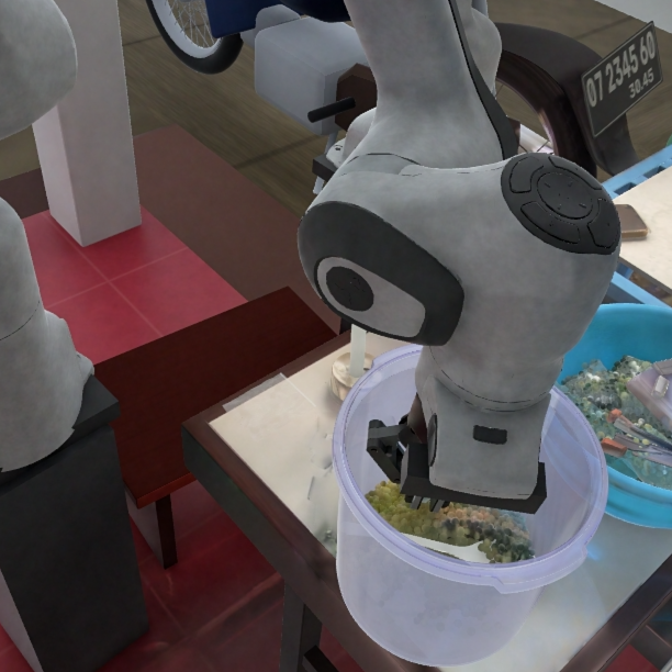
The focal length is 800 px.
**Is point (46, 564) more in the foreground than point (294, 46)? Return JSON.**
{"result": true}

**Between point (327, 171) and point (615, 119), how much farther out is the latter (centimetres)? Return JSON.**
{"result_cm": 37.3}

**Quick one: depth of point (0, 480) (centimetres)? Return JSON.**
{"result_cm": 71.8}

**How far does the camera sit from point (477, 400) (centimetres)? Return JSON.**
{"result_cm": 49.0}

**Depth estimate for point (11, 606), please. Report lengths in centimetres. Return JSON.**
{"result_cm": 85.9}

